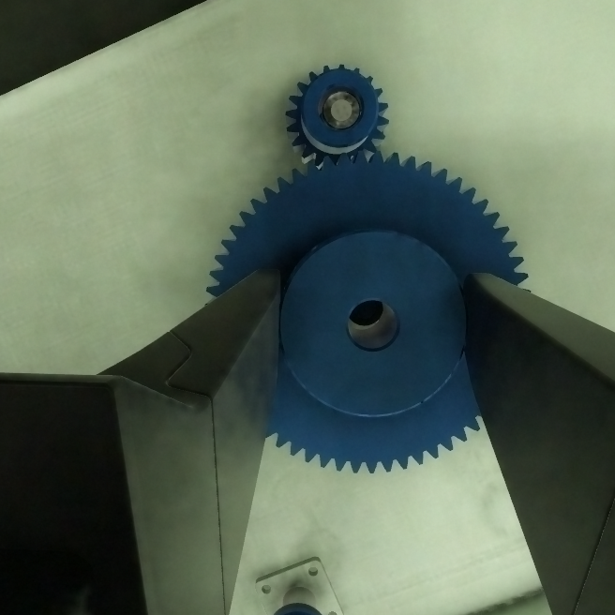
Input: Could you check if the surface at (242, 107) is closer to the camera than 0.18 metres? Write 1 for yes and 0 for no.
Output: 1
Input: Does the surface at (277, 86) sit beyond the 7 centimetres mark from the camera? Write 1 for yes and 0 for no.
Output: 1
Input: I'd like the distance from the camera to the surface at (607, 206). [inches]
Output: The surface at (607, 206) has a depth from the camera of 5.6 inches.
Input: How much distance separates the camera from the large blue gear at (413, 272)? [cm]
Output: From the lens, the large blue gear at (413, 272) is about 10.5 centimetres away.
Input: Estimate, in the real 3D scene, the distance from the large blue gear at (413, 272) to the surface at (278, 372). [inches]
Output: The straight-line distance between the large blue gear at (413, 272) and the surface at (278, 372) is 1.3 inches.
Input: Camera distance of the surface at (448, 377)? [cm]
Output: From the lens, the surface at (448, 377) is about 10.8 centimetres away.
